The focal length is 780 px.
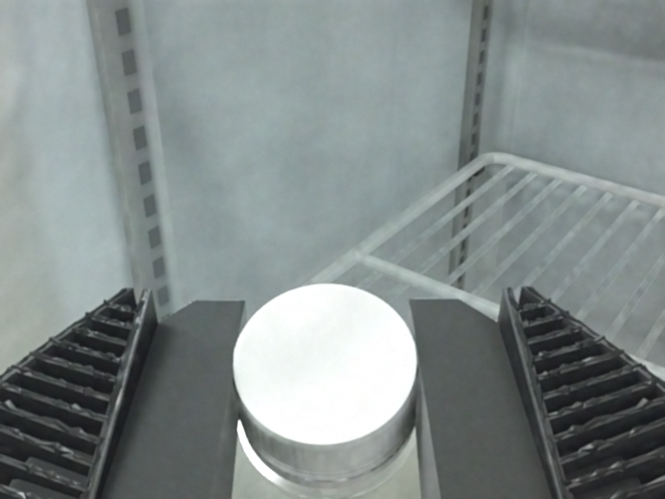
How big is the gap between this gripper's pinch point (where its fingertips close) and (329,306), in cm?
1.3

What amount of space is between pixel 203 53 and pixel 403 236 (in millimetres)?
224

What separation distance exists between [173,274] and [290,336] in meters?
0.204

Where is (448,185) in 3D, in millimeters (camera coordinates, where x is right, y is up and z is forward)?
(73, 40, 492)

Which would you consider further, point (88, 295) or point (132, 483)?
point (88, 295)

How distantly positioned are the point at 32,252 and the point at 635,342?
44.7cm

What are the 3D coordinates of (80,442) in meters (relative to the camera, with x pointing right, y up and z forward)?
(-0.033, -0.026, 0.104)

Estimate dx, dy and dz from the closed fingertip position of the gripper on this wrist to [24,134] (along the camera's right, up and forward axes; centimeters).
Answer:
(-9.7, 4.8, 10.9)

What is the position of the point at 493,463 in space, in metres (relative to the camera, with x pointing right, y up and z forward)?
(0.021, -0.028, 0.104)

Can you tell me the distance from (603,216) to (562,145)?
57mm

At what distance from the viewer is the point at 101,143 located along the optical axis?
277 millimetres

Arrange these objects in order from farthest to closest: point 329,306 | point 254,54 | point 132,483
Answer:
point 254,54 → point 329,306 → point 132,483

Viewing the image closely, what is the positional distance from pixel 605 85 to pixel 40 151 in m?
0.371

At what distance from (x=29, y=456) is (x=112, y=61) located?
185 mm

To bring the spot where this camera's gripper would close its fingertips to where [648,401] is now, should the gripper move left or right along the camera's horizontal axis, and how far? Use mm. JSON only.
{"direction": "right", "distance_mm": 44}

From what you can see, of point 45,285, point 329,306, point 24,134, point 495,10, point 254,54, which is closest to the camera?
point 329,306

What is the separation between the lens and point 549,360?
116mm

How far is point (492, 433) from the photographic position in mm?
109

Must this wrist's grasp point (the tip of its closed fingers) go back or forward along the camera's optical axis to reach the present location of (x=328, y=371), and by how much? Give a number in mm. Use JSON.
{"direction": "back", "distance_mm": 20}

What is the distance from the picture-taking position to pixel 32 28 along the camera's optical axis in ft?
0.790

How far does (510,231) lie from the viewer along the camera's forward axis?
1.947 ft

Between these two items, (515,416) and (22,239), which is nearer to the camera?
(515,416)

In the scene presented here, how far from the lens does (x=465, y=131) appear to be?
1.675 feet

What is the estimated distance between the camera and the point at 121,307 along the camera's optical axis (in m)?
0.124

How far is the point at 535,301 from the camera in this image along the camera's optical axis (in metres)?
0.126

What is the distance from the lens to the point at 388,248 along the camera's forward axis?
482 millimetres
